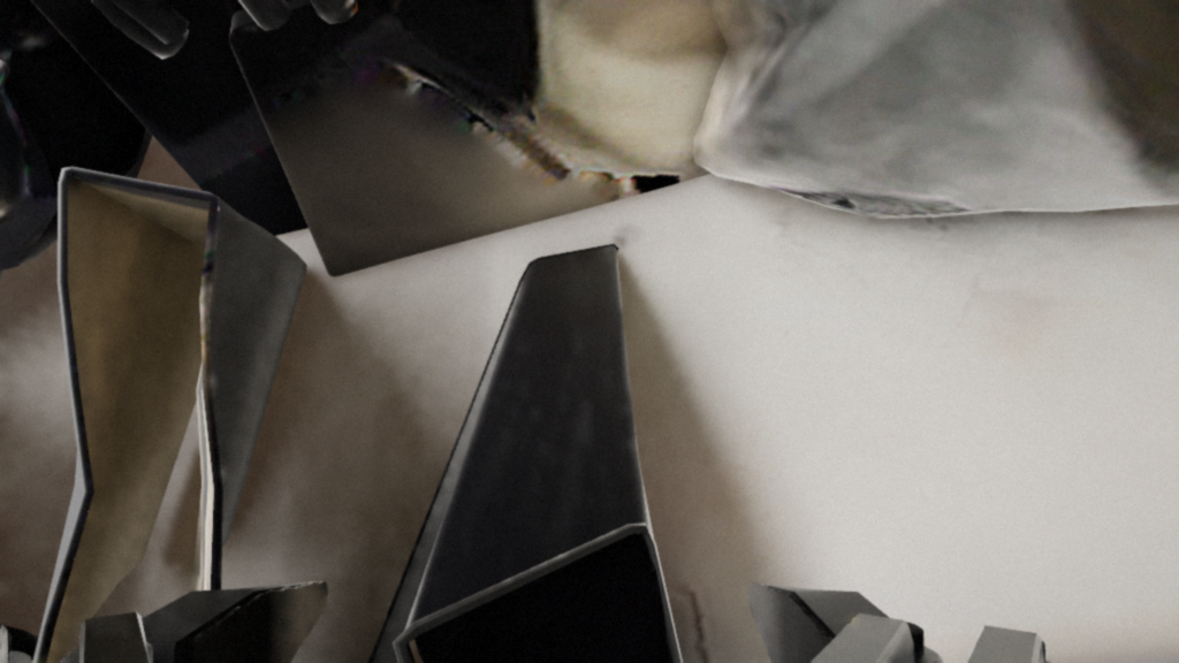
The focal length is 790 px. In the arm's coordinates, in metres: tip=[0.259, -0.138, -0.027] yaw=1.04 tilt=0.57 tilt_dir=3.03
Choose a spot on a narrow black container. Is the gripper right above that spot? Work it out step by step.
Narrow black container: at (570, 478)
Going straight down, the gripper lands at: (611, 648)
Offset right in the image ≈ 0.006 m, ignoring height (the point only appears left of the landing spot because of the viewpoint)
Offset up in the image ≈ 0.025 m
Image right, in the arm's axes = (cos(yaw), sin(yaw)) = (cos(1.04), sin(1.04)) = (0.506, 0.862)
Image up, in the arm's axes = (-sin(yaw), cos(yaw)) = (-0.862, 0.506)
Move = offset right × image right + offset up × image up = 0.006 × (0.506, 0.862) + 0.025 × (-0.862, 0.506) = (-0.019, 0.018) m
New position = tip + move = (0.259, -0.138) + (-0.019, 0.018) = (0.240, -0.120) m
Length of the move = √((-0.019)² + 0.018²) = 0.026 m
Lined up (within 0.02 m)? 0.026 ≥ 0.02, so no
